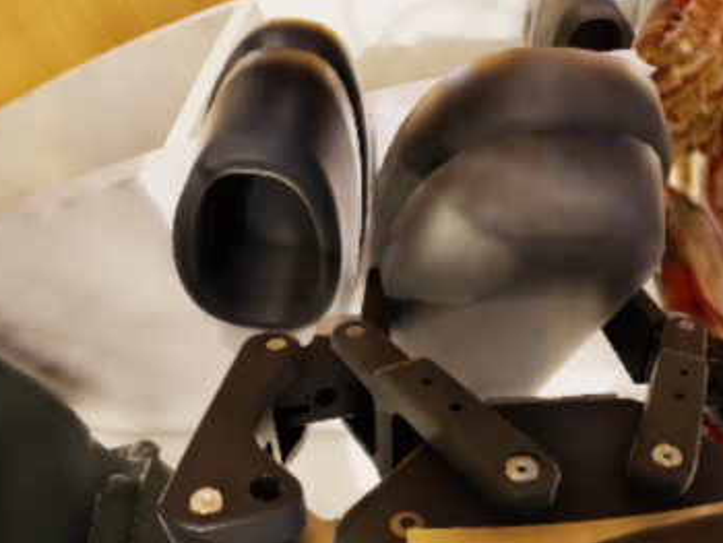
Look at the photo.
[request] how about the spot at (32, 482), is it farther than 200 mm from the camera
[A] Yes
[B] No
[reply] [A]
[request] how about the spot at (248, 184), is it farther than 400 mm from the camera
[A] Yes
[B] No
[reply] [B]
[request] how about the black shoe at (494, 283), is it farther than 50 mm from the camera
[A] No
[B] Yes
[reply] [B]
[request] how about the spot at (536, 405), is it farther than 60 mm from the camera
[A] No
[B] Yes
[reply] [B]
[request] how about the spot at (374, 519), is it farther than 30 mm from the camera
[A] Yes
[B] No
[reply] [A]
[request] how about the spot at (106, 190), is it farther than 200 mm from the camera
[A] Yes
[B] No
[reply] [A]
